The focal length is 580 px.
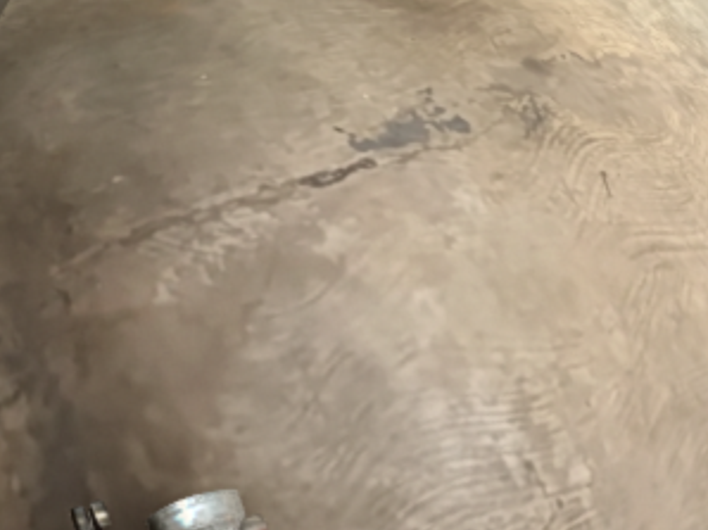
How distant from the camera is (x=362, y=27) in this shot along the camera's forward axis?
1.446ft

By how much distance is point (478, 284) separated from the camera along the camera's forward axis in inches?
13.17

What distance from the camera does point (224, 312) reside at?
283 millimetres

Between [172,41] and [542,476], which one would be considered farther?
[172,41]

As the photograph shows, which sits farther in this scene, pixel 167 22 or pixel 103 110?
pixel 167 22

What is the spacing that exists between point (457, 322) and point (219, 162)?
0.163 metres

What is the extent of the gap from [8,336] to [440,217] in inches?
9.88

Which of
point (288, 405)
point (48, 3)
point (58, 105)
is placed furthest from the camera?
point (48, 3)

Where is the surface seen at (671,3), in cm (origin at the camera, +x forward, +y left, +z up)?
(69.5, -45.6, 37.3)

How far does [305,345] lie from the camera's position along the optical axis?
0.285 metres

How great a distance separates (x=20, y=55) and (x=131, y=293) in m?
0.211

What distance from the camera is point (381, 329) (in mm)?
301

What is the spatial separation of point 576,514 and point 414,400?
0.359 feet

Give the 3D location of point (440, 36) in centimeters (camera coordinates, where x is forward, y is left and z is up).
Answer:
(46.2, -7.6, 19.0)

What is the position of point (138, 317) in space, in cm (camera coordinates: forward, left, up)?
(26.9, 10.4, -2.5)

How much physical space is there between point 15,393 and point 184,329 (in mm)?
88

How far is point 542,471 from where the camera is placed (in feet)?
0.930

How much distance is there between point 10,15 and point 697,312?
553 millimetres

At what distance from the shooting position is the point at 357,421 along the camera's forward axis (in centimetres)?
27.2

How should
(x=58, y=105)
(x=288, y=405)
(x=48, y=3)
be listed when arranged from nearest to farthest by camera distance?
(x=288, y=405)
(x=58, y=105)
(x=48, y=3)

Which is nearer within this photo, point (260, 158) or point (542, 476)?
point (542, 476)

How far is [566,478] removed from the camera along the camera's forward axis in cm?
28.5

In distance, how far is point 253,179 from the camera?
0.331m
